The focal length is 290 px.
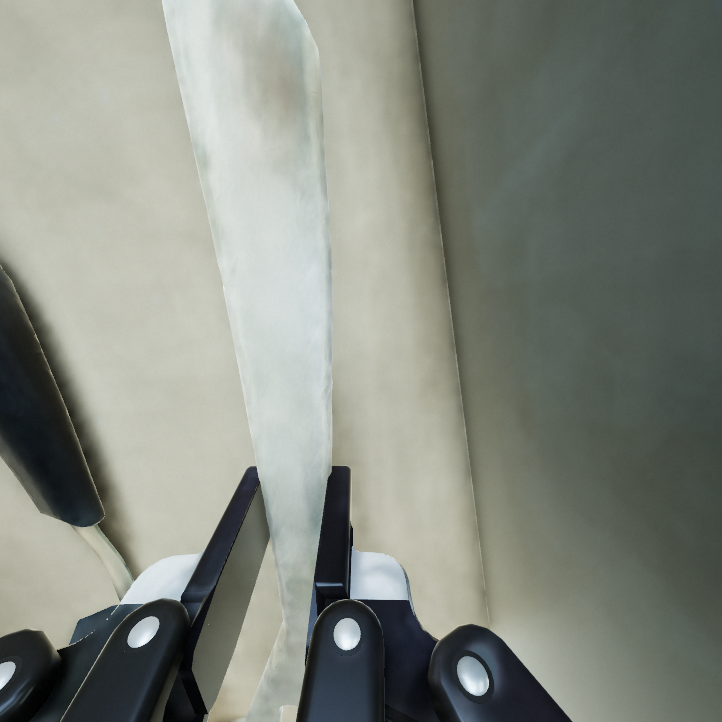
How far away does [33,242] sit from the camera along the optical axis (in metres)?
0.103

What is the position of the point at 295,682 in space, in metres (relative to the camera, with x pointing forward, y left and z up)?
(0.114, 0.026, -0.130)

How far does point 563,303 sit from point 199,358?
127mm

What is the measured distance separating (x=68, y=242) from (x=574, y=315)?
0.159m

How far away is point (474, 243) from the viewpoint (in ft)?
0.327

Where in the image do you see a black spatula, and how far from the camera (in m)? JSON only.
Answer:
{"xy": [3, 346], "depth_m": 0.095}

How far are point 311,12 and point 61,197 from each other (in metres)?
0.102

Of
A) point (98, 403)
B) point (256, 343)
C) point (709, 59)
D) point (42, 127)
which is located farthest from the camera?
point (98, 403)

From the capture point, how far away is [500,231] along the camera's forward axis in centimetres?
8.5

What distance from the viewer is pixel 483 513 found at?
159 mm

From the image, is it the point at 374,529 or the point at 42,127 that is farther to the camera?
the point at 374,529

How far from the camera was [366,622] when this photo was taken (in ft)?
0.155

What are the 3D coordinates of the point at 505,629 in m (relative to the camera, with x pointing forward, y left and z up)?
(0.174, -0.087, -0.163)

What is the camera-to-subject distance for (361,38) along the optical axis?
10.0 centimetres

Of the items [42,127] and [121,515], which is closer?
[42,127]

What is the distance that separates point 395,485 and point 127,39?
0.654ft

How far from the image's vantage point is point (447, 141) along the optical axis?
10.0 centimetres

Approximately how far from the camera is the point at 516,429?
103 mm
